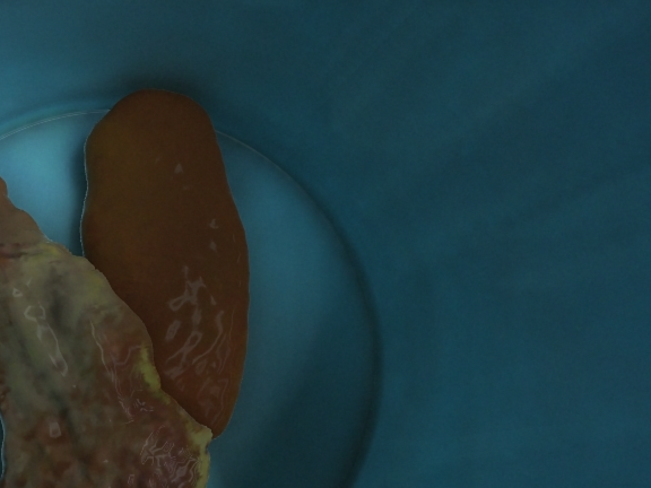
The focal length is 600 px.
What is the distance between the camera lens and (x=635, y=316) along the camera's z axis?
8.6 cm

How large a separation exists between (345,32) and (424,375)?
0.068 meters

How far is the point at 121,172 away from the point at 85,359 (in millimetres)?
37

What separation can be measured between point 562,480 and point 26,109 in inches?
4.25

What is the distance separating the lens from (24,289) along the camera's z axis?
8.9cm

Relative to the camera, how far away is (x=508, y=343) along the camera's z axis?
0.345ft

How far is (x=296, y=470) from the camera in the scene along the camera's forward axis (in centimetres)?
12.0

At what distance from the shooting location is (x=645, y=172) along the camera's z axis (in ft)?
0.286

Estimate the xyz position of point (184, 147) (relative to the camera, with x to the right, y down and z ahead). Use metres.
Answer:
(-0.027, -0.019, 0.116)

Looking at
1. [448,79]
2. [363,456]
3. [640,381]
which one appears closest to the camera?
[640,381]

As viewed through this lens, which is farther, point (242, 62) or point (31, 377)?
point (242, 62)

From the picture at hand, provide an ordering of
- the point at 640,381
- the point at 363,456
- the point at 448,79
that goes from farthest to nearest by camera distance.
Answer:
the point at 363,456, the point at 448,79, the point at 640,381

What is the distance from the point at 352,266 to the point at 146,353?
6.1cm

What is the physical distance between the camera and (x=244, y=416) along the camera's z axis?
0.118m

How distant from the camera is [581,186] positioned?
0.095 meters

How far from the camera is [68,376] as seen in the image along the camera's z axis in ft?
0.295

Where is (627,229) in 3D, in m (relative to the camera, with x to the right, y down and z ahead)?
(0.044, -0.002, 0.089)

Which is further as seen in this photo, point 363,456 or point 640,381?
point 363,456

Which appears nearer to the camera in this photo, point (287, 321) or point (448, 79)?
point (448, 79)

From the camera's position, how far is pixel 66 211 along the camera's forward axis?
0.373 feet

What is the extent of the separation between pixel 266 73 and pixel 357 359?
65mm

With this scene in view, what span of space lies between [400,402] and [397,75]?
0.066 metres

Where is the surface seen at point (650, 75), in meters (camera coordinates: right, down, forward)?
(0.045, -0.023, 0.084)
